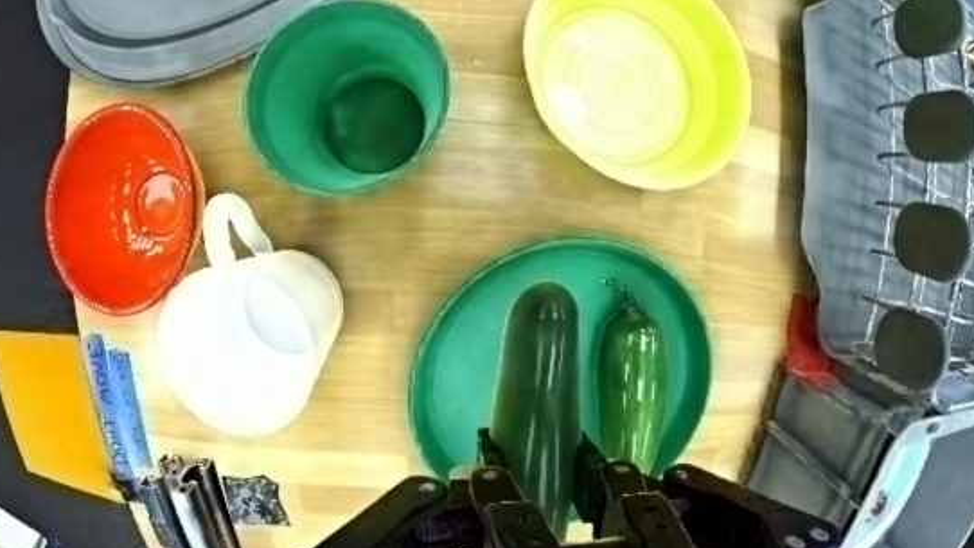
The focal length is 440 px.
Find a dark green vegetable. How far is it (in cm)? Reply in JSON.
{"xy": [532, 353], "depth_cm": 13.6}
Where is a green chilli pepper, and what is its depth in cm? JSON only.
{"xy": [640, 338], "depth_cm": 21.6}
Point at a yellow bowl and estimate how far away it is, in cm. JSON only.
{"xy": [674, 106], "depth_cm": 20.9}
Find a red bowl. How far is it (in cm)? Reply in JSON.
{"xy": [139, 230], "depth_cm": 21.4}
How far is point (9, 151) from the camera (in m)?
0.770
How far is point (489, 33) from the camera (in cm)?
19.5
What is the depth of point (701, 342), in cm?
23.9
